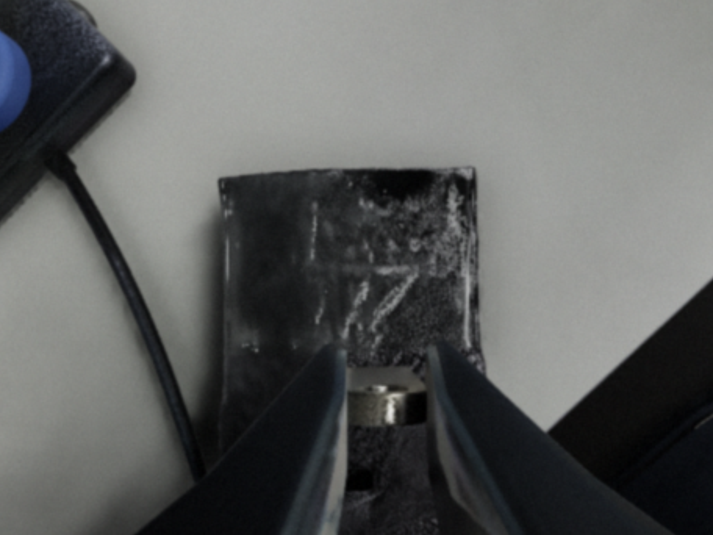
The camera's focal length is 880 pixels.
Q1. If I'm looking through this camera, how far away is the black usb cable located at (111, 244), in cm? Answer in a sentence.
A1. From where the picture was taken, the black usb cable located at (111, 244) is about 24.7 centimeters away.

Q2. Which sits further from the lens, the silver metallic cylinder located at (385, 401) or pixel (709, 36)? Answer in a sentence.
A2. Of pixel (709, 36) and the silver metallic cylinder located at (385, 401), the one with the larger depth is pixel (709, 36).

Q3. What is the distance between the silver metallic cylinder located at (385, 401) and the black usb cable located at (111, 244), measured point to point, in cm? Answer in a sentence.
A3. Taking depth into account, the silver metallic cylinder located at (385, 401) and the black usb cable located at (111, 244) are 14.9 centimeters apart.

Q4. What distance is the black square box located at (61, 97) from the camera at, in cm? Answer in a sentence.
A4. The black square box located at (61, 97) has a depth from the camera of 24.2 centimeters.

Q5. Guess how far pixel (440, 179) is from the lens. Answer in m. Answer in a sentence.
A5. Pixel (440, 179) is at a depth of 0.217 meters.

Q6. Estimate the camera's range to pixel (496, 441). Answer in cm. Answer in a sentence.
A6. Looking through the camera, pixel (496, 441) is about 9.6 centimeters away.

